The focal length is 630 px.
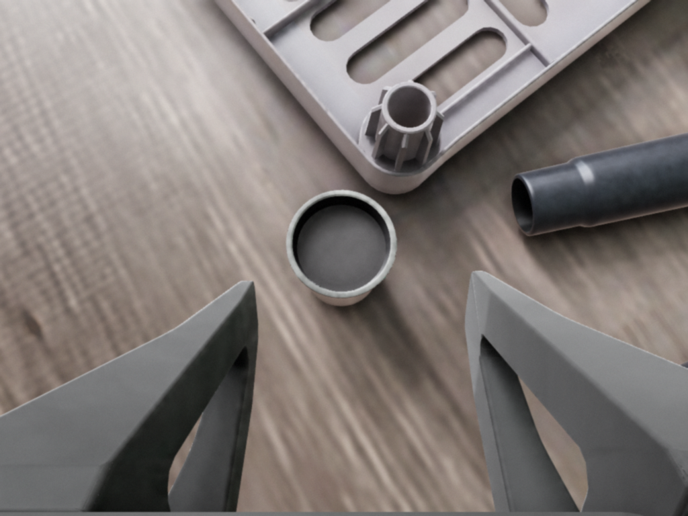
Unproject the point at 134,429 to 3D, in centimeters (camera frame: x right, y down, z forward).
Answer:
(-2.2, 1.8, 6.6)

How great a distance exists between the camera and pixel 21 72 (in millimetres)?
208

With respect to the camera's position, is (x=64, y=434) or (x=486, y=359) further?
(x=486, y=359)

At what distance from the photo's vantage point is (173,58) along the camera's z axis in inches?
8.25

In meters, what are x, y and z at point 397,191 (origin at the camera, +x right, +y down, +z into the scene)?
(0.017, -0.021, 0.197)

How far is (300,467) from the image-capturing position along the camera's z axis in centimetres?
18.5

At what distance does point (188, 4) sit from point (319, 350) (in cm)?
12.5

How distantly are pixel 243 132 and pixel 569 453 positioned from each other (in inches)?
5.56

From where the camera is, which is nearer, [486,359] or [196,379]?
[196,379]

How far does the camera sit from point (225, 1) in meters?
0.197

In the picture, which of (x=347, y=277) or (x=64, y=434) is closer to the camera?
(x=64, y=434)

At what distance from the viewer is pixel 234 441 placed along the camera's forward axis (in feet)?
0.375

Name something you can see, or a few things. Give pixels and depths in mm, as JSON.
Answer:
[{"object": "long black tube", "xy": [628, 172], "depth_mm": 180}, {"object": "short dark foot tube", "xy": [334, 267], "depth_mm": 162}, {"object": "gray perforated shelf panel", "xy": [393, 136], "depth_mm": 166}]

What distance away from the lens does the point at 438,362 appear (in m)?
0.191

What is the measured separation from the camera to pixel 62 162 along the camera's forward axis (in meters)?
0.202

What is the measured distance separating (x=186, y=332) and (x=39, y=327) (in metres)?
0.118

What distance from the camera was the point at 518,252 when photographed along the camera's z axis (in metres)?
0.197

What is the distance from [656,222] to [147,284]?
6.36 inches
